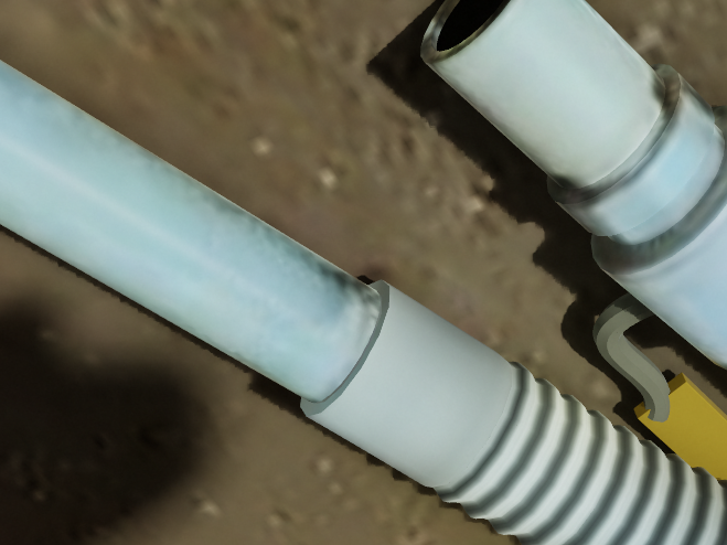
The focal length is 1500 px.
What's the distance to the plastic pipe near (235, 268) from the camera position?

About 31.2 centimetres.

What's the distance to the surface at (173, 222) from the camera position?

About 30.8 centimetres.

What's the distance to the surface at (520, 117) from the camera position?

About 29.0 centimetres.

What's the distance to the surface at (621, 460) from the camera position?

About 33.8 centimetres.

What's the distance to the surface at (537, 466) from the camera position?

About 33.1 centimetres.

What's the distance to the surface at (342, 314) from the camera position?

About 32.1 centimetres.

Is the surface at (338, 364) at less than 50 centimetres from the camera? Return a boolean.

True

